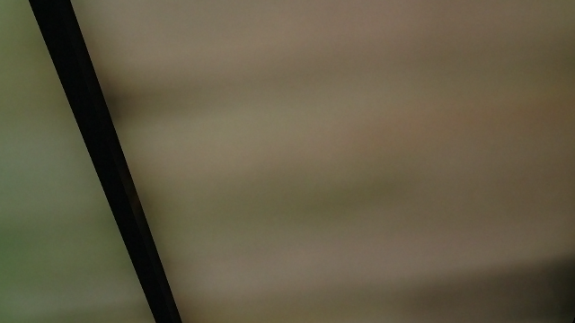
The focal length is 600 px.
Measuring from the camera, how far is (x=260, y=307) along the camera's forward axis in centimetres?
115.7

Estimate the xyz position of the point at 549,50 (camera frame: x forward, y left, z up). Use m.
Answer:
(0.842, -0.368, 0.156)

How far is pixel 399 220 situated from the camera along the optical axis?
103.5cm

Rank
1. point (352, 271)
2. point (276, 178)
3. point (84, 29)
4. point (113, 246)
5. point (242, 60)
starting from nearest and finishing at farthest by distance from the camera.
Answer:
point (84, 29)
point (242, 60)
point (276, 178)
point (113, 246)
point (352, 271)

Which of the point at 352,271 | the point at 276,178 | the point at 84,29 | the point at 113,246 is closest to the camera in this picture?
the point at 84,29

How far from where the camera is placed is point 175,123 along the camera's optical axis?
864 millimetres

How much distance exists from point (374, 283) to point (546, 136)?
1.364ft

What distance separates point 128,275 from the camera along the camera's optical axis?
106.5cm

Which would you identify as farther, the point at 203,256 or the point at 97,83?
the point at 203,256

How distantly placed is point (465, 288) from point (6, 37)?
91.6cm

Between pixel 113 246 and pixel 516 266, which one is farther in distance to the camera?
pixel 516 266

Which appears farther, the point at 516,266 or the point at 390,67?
the point at 516,266

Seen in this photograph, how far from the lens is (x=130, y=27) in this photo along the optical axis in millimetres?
763

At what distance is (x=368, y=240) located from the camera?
3.480 ft

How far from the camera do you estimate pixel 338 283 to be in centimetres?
113.0

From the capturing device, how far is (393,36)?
31.69 inches

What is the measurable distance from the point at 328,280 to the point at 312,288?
3.6 centimetres

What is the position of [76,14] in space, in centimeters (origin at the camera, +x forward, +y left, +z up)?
(74.6, 26.2, 18.3)

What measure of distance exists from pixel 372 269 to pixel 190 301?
0.345 m

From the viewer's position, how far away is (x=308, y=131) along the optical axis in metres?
0.894

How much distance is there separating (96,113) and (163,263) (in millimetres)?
362

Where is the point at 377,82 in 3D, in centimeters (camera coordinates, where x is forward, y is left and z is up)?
(85.0, -12.8, 11.2)

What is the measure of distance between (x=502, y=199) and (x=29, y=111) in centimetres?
76.4
